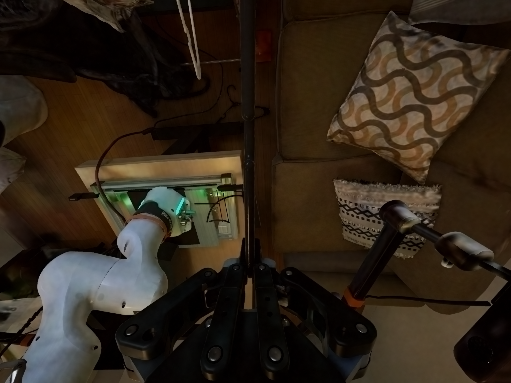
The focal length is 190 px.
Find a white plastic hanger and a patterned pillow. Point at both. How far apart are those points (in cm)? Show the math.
White plastic hanger: pixel (199, 75), depth: about 61.5 cm
Patterned pillow: pixel (400, 109), depth: about 67.8 cm
Difference across the image: about 69.9 cm
Depth difference = 67.8 - 61.5 = 6.3 cm
Total distance = sqrt(difference across the image^2 + depth difference^2) = sqrt(69.9^2 + 6.3^2) = 70.2 cm
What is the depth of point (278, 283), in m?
0.129
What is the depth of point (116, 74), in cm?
103.1
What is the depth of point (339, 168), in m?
1.011
